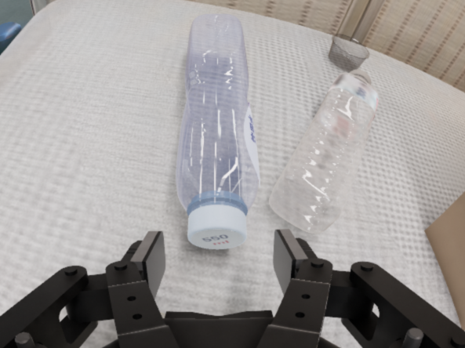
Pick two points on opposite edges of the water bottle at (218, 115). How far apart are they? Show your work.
True size ≈ 4.8 cm
Edge pixels: (182, 115), (251, 115)
Size in the image = 251 - 182 = 69 px
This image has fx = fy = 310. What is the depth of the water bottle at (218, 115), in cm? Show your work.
Distance from the camera = focal length * true size / size in the image = 310 * 4.8 / 69 = 21.6 cm
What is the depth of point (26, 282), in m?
0.175
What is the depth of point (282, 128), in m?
0.284
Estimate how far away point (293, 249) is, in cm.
12.3
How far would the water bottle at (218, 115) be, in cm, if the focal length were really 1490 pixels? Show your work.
Distance from the camera = focal length * true size / size in the image = 1490 * 4.8 / 69 = 103.7 cm
